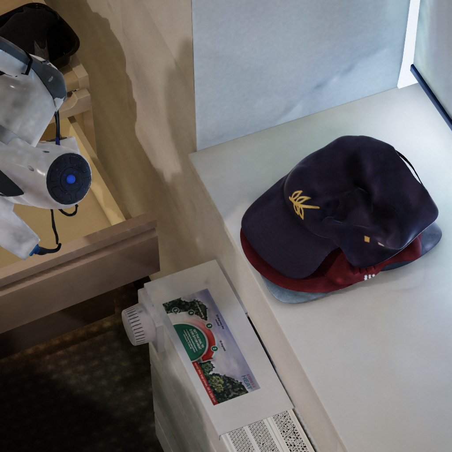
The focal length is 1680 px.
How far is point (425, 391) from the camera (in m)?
2.318
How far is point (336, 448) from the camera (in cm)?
236.9
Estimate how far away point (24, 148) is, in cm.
218.9
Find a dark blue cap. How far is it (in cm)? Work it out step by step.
Location: (361, 182)
Edge pixels: (266, 262), (411, 164)
Size in the image = √((411 − 266)² + (262 − 164)²) = 175 px
Actual size ≈ 24.9 cm
Distance = focal length × actual size / size in the image = 1680 × 24.9 / 175 = 239.0 cm
